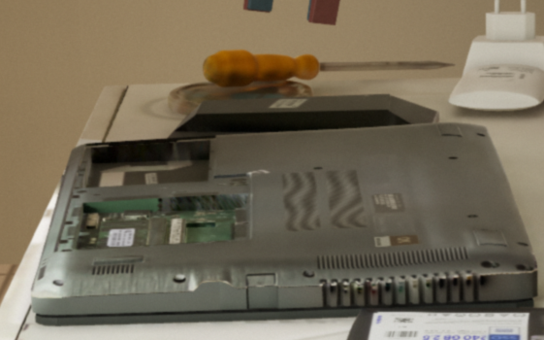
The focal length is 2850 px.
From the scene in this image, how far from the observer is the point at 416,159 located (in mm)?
1680

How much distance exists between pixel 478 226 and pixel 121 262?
191mm

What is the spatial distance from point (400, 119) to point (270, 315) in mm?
431

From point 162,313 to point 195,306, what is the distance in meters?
0.017

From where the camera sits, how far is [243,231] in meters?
1.531

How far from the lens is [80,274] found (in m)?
1.457

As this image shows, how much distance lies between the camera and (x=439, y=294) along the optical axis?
1.438m

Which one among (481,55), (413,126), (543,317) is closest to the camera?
(543,317)

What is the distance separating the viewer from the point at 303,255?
1468 millimetres

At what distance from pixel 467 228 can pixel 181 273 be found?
15.9 cm

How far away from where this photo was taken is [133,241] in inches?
60.42

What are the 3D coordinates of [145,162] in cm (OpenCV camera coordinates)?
(-7.9, -0.5, 177.9)

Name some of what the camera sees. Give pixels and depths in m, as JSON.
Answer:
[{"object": "dark grey upturned laptop", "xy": [332, 198], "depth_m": 1.592}, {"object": "white plug charger", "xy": [493, 80], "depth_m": 1.943}, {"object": "solid state drive", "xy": [446, 332], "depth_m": 1.378}, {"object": "yellow screwdriver", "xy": [222, 67], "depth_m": 1.981}]

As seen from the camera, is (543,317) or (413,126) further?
(413,126)

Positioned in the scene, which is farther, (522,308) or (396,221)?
(396,221)

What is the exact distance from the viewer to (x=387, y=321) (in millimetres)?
1402

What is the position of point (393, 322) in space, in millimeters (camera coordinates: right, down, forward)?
(59, 74, 1400)

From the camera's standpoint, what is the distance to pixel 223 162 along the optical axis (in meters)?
1.702
